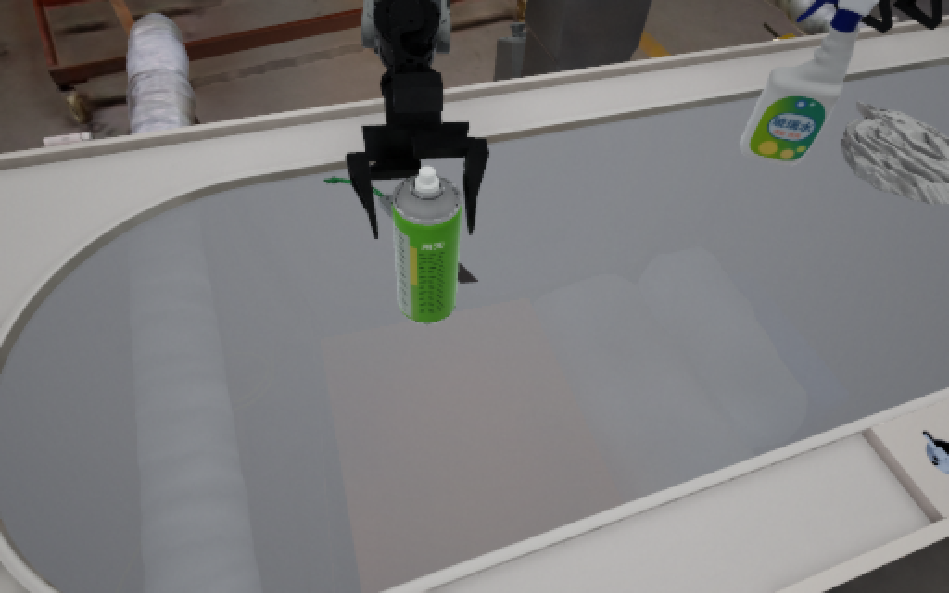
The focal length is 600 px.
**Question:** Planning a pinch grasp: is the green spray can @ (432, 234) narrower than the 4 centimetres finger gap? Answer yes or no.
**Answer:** no

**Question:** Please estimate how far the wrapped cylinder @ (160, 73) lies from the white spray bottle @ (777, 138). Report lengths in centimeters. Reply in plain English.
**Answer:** My estimate is 91.7 centimetres.

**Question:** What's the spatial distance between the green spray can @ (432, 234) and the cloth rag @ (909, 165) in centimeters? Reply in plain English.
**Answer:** Just about 71.6 centimetres.

